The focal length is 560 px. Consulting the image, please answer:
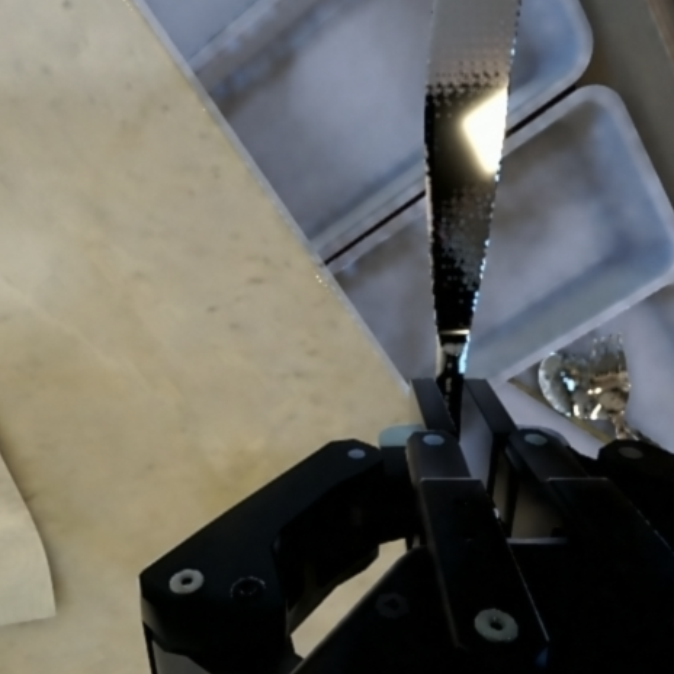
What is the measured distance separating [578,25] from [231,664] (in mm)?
339

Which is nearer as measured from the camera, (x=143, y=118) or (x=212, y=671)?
(x=212, y=671)

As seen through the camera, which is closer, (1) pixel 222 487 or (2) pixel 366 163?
(1) pixel 222 487

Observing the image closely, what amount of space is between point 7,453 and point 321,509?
0.651 ft

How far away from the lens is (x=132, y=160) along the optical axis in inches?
8.21

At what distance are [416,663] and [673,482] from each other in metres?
0.068

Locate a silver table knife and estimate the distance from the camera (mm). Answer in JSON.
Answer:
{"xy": [475, 15], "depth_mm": 135}

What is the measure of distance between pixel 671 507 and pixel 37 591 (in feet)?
0.863

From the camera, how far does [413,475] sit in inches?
4.41

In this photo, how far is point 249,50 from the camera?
12.95 inches

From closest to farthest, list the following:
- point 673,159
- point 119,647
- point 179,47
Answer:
point 119,647
point 673,159
point 179,47

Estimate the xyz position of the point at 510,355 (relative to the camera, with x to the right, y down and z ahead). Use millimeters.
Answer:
(112, 14, 365)

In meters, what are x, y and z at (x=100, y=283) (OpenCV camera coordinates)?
(-0.094, -0.020, 0.221)

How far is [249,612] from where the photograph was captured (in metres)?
0.075

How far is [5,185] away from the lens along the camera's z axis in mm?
210

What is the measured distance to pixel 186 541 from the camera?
9.0 centimetres

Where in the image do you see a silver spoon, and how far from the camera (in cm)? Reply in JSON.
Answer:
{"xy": [568, 381], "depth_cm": 40.7}

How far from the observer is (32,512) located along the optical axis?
0.815 feet

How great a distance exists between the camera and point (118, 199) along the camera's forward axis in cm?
21.2
